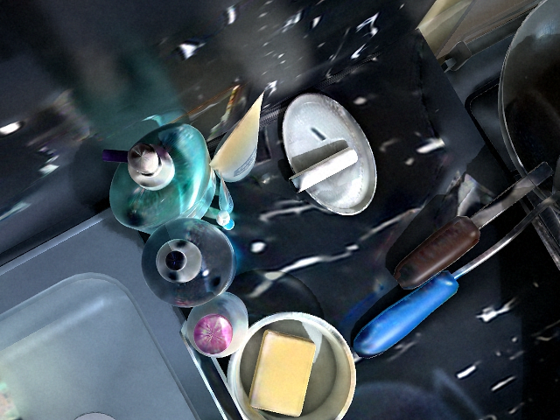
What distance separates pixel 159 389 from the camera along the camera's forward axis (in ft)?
2.435

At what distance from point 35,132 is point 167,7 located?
0.410 ft

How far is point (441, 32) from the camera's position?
0.739 meters

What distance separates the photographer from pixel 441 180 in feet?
2.053

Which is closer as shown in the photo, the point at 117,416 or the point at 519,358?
the point at 519,358

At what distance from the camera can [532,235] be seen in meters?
0.625

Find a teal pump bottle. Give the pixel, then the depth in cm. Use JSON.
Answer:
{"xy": [157, 169], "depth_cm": 39.5}

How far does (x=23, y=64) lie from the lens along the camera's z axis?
0.914ft

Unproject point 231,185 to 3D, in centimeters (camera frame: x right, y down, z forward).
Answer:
(-5.2, -2.7, 61.2)

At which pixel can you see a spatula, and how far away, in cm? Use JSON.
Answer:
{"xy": [394, 328], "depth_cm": 59.2}

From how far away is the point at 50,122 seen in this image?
357mm

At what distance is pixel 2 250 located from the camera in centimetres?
58.5

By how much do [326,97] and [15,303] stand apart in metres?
0.387

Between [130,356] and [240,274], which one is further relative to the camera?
[130,356]

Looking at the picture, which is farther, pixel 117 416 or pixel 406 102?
pixel 117 416

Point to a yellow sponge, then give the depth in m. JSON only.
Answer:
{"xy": [281, 374], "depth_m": 0.561}

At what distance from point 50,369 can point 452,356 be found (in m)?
0.497

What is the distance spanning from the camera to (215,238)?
46.3 cm

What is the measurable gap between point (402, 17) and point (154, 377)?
0.525 meters

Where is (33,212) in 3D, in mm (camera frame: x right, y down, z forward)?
(-222, 2, 518)
